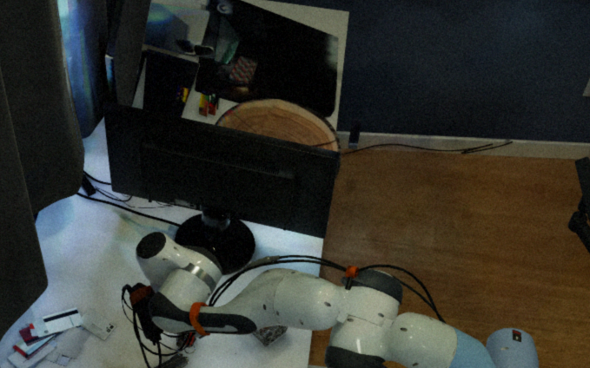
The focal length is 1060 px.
A string stretched from the spot at pixel 95,189 to the black monitor at 138,169 would measure 0.27 m.
Between the spot at pixel 341,115 and the spot at pixel 230,338, the one that comes first in depth is the spot at pixel 230,338.
The camera sees the black monitor at 138,169 at a depth of 2.61 m.
The spot at pixel 43,362 sits 2.52 m from the camera.
The card at 19,348 lies at roughly 2.53 m from the camera.
